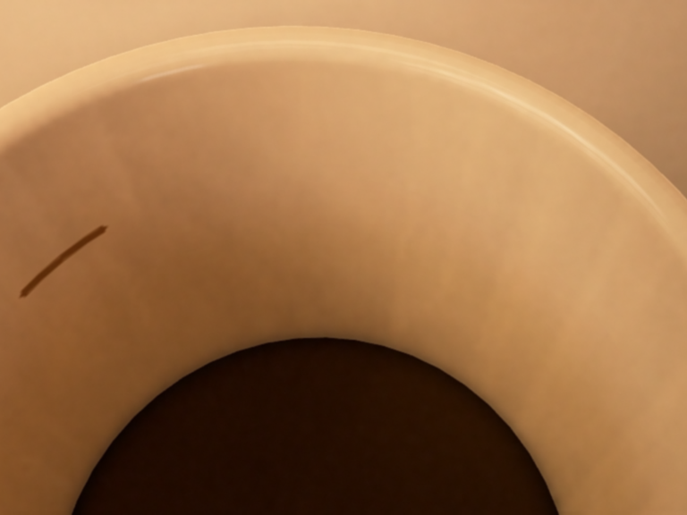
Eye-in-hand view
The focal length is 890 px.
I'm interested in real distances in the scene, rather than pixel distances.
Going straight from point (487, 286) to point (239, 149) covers 3.5 centimeters.
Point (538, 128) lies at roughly 8.3 centimeters from the camera.
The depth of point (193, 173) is 10.0 centimeters.
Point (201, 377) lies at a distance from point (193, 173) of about 4.8 centimeters.
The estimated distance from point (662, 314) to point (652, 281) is 0.3 centimeters.
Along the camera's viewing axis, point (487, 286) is 11.1 centimeters out.
